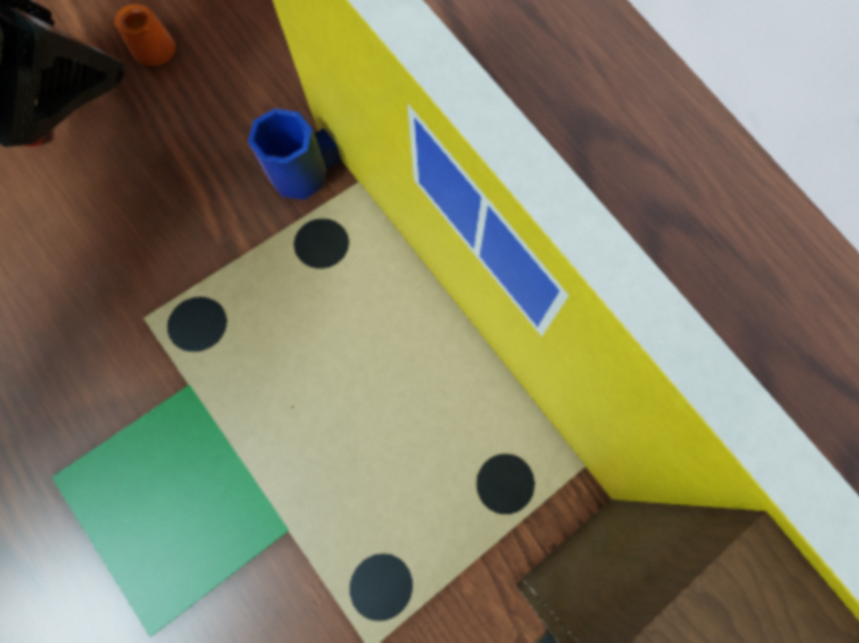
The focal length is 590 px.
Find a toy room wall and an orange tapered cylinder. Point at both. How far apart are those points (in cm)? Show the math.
Toy room wall: pixel (389, 355), depth ~ 37.7 cm
Orange tapered cylinder: pixel (157, 45), depth ~ 40.9 cm
Gap across the image ~ 26.8 cm
Depth gap = 40.9 - 37.7 = 3.2 cm
Total distance = sqrt(gap across the image**2 + depth gap**2) = sqrt(26.8**2 + 3.2**2) = 27.0 cm
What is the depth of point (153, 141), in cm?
40.6
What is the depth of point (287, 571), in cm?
34.2
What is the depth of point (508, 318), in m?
0.31
